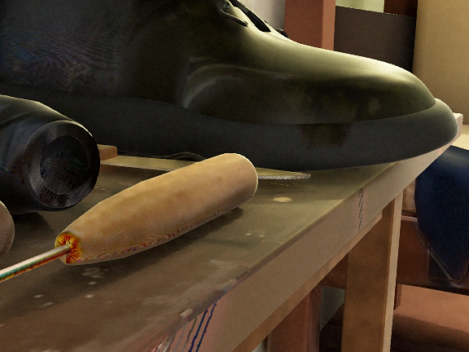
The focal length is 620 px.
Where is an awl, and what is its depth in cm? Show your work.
Pixel: (173, 201)
Endpoints: (99, 203), (119, 258)
Apparent size = sqrt((119 - 99)^2 + (258 - 203)^2) = 59 px
Physical size: about 1.6 cm
Distance = focal length * physical size / apparent size = 620 * 1.6 / 59 = 16.8 cm
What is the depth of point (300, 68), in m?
0.290
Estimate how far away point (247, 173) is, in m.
0.224
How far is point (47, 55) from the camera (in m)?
0.344
